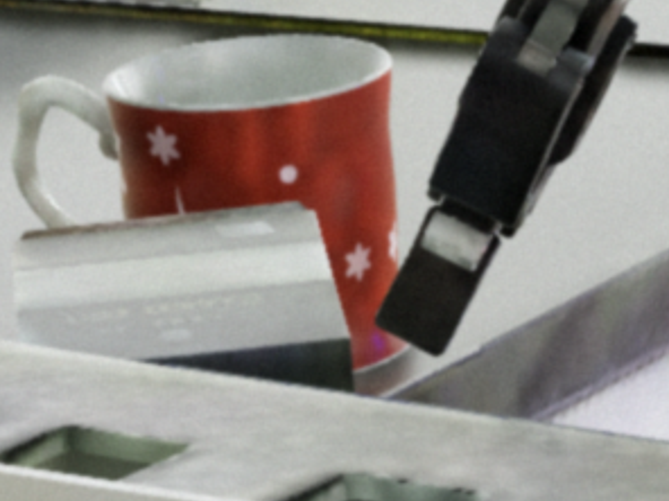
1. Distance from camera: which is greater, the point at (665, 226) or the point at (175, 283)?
The point at (665, 226)
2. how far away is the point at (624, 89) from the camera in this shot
1.82 m
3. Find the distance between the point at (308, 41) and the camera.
1.55 m
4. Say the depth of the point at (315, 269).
1.30 m
